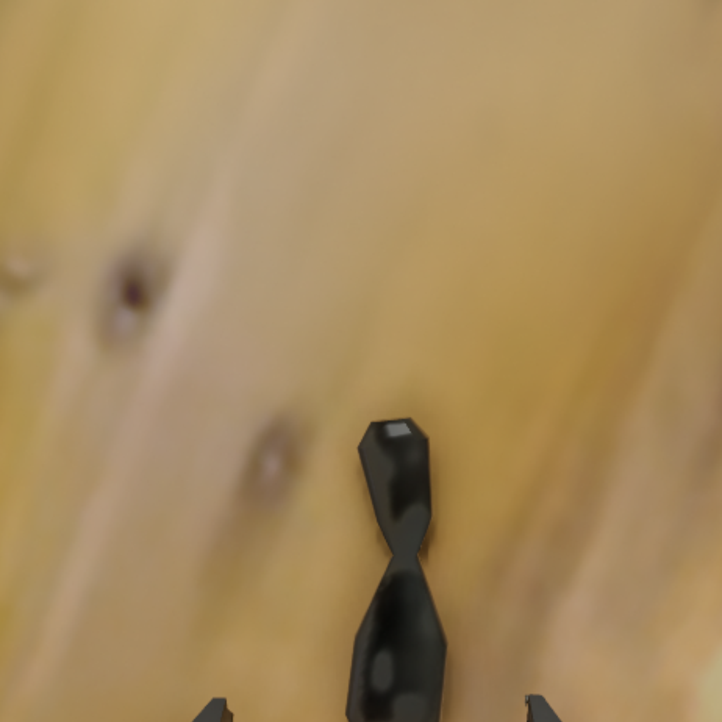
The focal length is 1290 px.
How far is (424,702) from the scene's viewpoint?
0.159 metres

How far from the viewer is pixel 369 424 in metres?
0.161

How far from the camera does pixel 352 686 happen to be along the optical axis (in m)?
0.160

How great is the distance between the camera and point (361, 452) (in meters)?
0.160

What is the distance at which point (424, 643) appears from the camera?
6.25 inches

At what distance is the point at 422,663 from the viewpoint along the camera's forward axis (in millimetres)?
159
